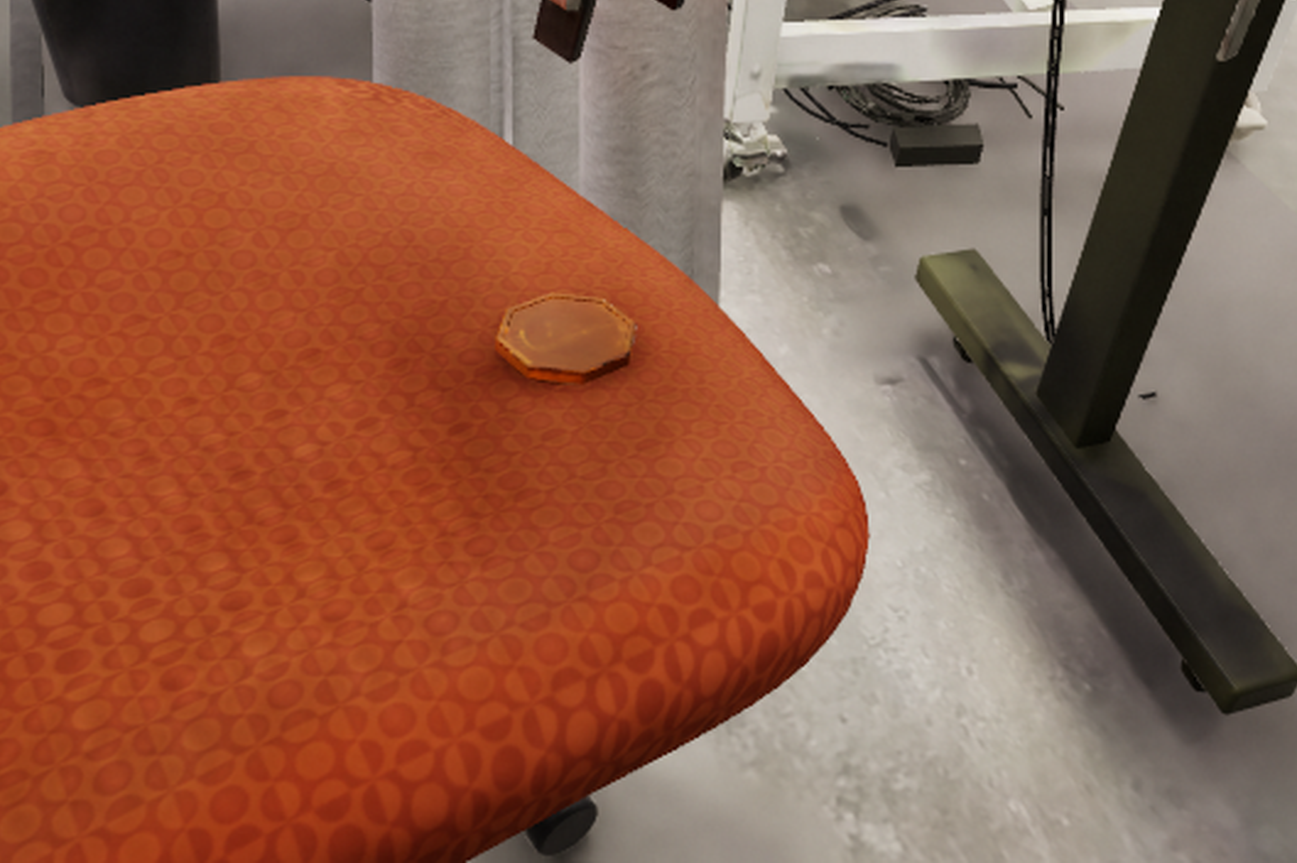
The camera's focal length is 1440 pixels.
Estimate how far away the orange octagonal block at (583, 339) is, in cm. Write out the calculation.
Real span ≈ 6.4 cm
Edges: (500, 330), (632, 345)
Span in pixels = sqrt((632 - 500)^2 + (345 - 330)^2) = 133 px
Distance = focal length * real span / span in pixels = 1440 * 6.4 / 133 = 69.3 cm
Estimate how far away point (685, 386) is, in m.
0.67
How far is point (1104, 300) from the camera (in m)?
1.27
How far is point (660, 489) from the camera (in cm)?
60.6
